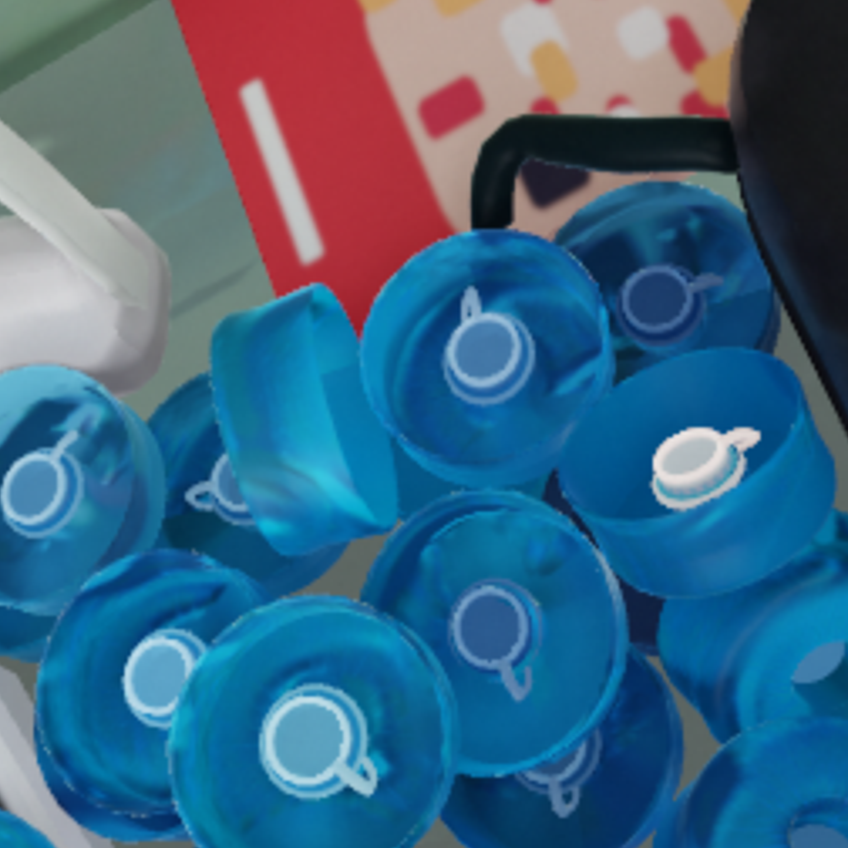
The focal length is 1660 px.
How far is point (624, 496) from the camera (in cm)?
37.2
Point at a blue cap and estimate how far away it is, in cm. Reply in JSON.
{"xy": [334, 785], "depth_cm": 32.9}
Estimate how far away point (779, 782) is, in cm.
31.3
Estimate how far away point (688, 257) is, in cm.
42.0
